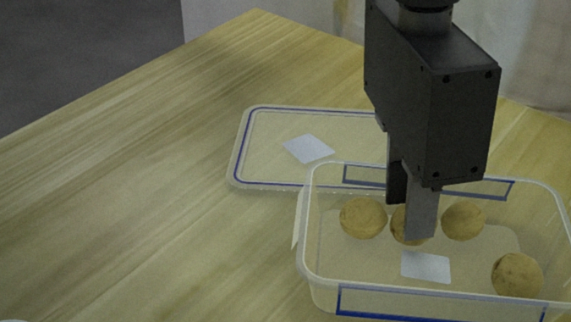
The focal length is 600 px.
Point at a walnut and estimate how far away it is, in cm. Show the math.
Position in the image: (507, 279)
Opposite edges: (491, 272), (542, 277)
Size in the image = sqrt((542 - 491)^2 + (277 - 272)^2) = 51 px
Physical size: about 3.8 cm
Distance from the camera = focal length * physical size / size in the image = 600 * 3.8 / 51 = 44.7 cm
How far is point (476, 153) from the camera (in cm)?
39.1
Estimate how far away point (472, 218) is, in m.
0.51
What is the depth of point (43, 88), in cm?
206.2
